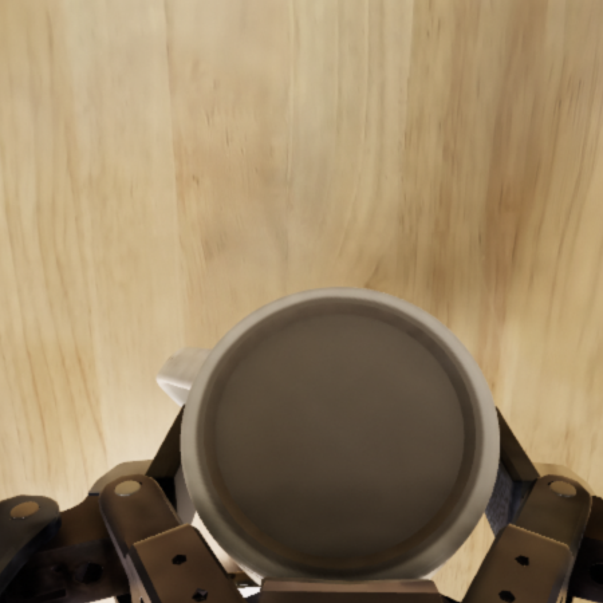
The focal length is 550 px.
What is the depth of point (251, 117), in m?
0.238
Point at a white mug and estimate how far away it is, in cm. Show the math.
Position in the image: (318, 409)
Edge pixels: (186, 485), (492, 399)
Span in pixels = sqrt((492 - 186)**2 + (485 - 399)**2) = 318 px
Physical span ~ 6.7 cm
Distance = focal length * physical span / span in pixels = 550 * 6.7 / 318 = 11.6 cm
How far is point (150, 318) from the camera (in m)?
0.275
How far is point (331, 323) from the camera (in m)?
0.131
